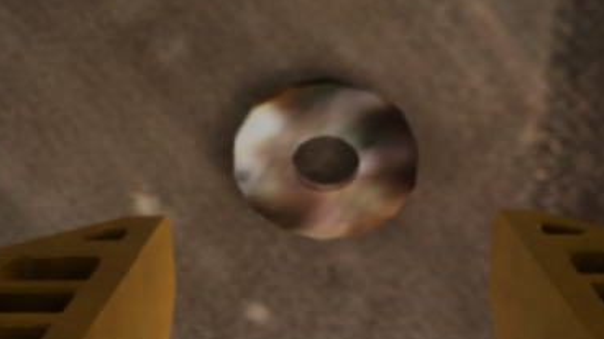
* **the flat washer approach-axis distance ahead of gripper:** 1.0 inches.
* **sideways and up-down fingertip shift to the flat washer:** 0.1 inches left, then 0.4 inches up.
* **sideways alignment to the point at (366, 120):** 0.2 inches right.
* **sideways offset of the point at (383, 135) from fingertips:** 0.3 inches right.
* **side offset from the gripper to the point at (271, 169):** 0.4 inches left.
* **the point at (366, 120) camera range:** 7.5 inches.
